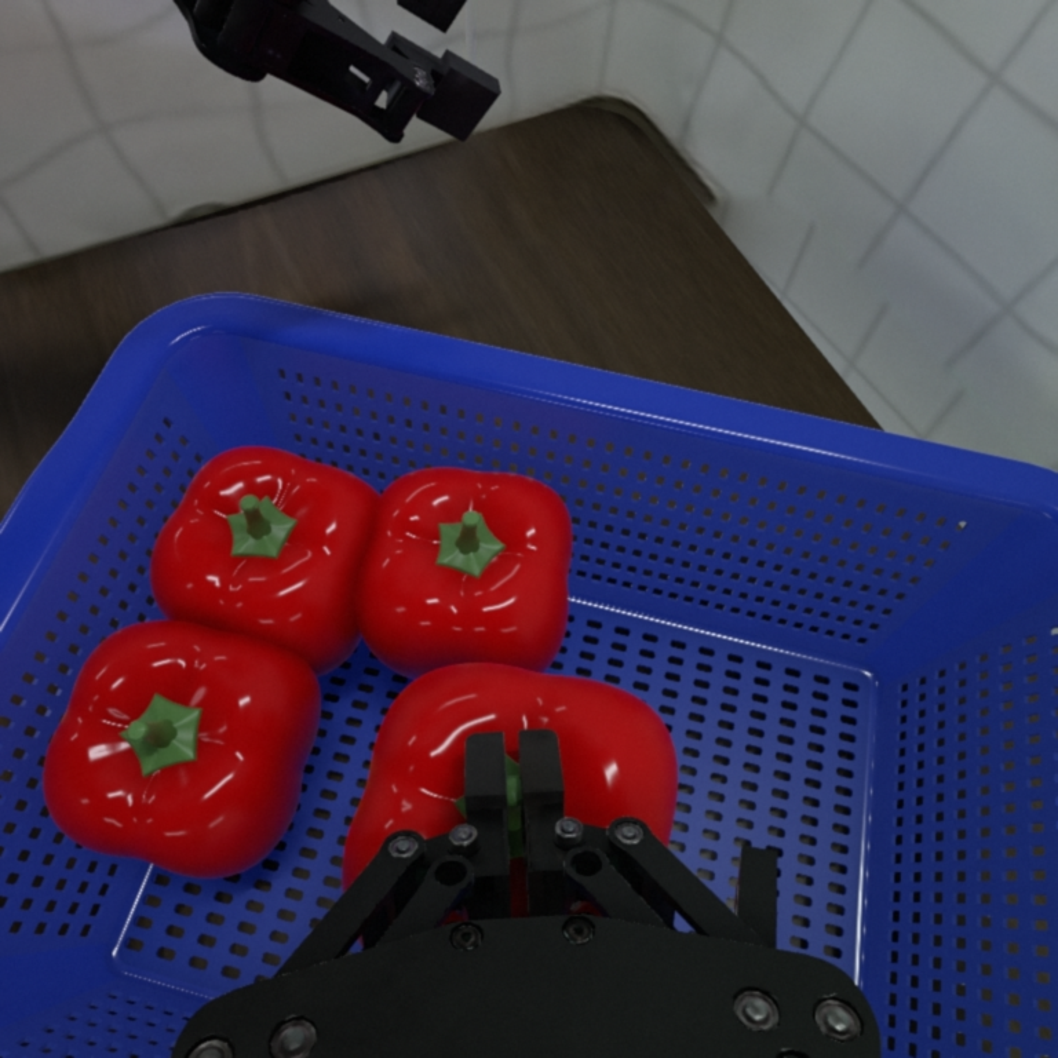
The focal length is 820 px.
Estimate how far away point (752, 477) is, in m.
0.29
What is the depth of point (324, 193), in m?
0.48
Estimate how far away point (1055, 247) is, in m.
0.34
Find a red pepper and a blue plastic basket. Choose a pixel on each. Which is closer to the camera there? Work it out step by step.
Red pepper: pixel (434, 546), depth ≈ 27.4 cm
Blue plastic basket: pixel (200, 369), depth ≈ 30.2 cm
Compare the depths: 27.4 < 30.2
Closer to the camera: red pepper
